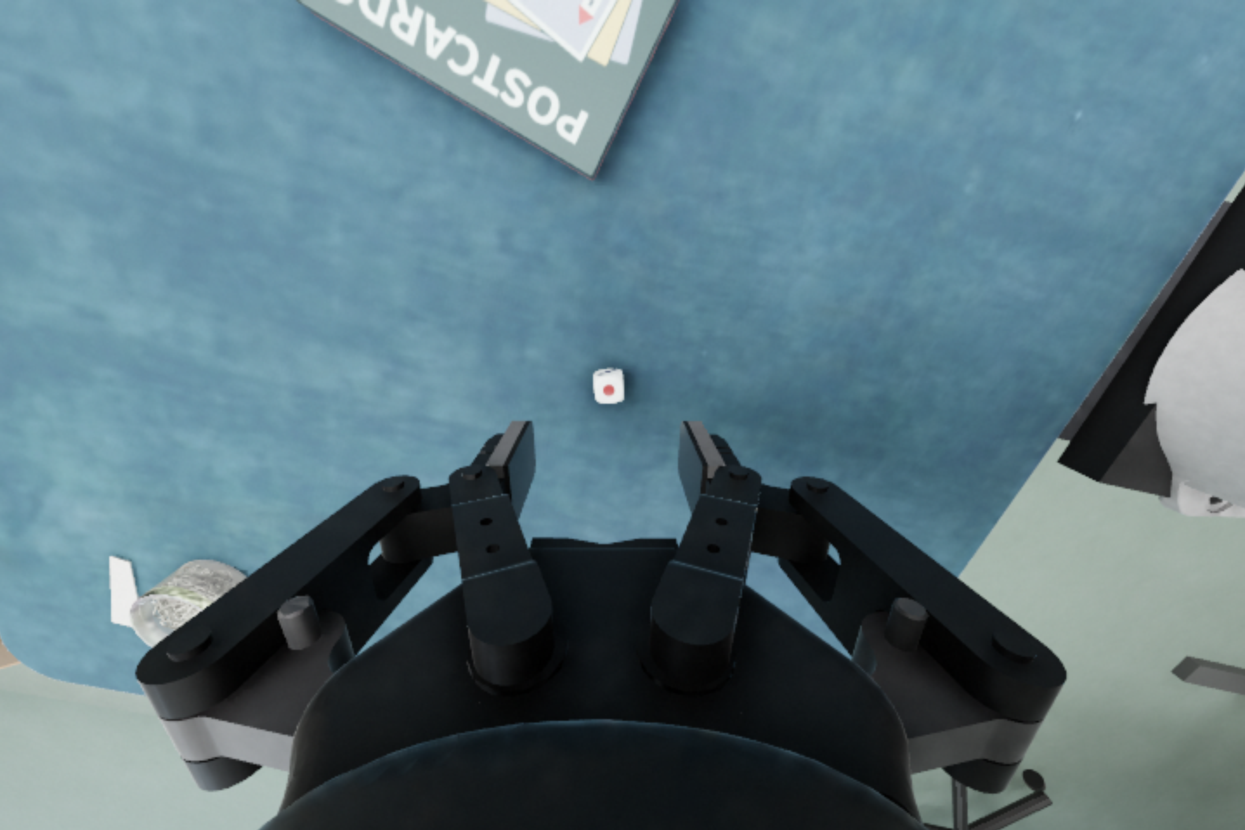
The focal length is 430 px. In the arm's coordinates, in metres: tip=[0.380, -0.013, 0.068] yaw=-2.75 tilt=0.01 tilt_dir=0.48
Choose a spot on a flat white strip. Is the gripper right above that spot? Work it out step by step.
Flat white strip: pixel (123, 569)
Spot straight below the gripper: (609, 376)
Error right in the image: about -0.356 m
Error up in the image: about -0.152 m
Image right, in the arm's axes = (cos(yaw), sin(yaw)) = (cos(-2.75), sin(-2.75)) = (-0.924, -0.382)
Image up, in the arm's axes = (-sin(yaw), cos(yaw)) = (0.382, -0.924)
Move = error right * image right + error up * image up = -0.356 * (-0.924, -0.382) + (-0.152) * (0.382, -0.924) = (0.271, 0.276) m
Goal = tip + move = (0.380, -0.013) + (0.271, 0.276) = (0.651, 0.263) m
Distance to move = sqrt(0.271^2 + 0.276^2) = 0.387 m
Lined up (within 0.02 m)? 0.387 >= 0.02, so no
